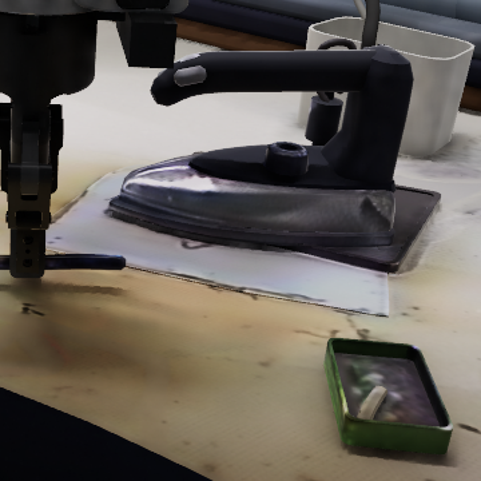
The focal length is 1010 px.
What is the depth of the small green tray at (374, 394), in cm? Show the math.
Physical size ≈ 6.1 cm
Edges: (330, 390), (443, 401)
Size in pixels = √((443 − 330)² + (401 − 390)²) = 114 px
Distance from the camera = focal length × physical size / size in pixels = 1010 × 6.1 / 114 = 54.0 cm
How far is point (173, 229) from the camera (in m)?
0.751
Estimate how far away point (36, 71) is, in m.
0.554
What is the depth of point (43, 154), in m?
0.580
